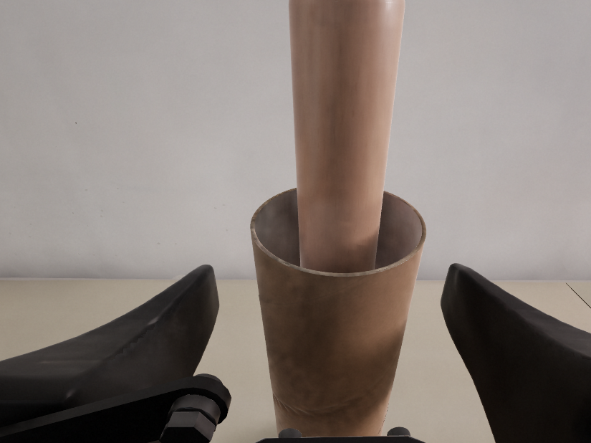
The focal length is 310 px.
Prompt: To aim at the spot at <42, 110>, where should the TCP go, across and up or down? (Unit: centimeters)
Response: Go 31.1 centimeters to the left and 4.7 centimeters up.

Prompt: How much should the claw move across and up or down to aim at the spot at <503, 80>? (Unit: centimeters)
Response: Go 18.6 centimeters to the right and 7.7 centimeters up.

Prompt: What does the arm have to do, in the gripper's frame, to bring its fingertips to the spot at <417, 6>? (Unit: centimeters)
Response: It's 8.7 centimeters to the right, 14.0 centimeters up and 25.1 centimeters forward.

Prompt: Is the spot at <503, 80> still farther away than 50 centimeters along the line the tool tip is pointing?
Response: No.

Prompt: Suppose you drive the end effector forward by 50 centimeters. Would you still come up short of the spot at <42, 110>?
Response: No.

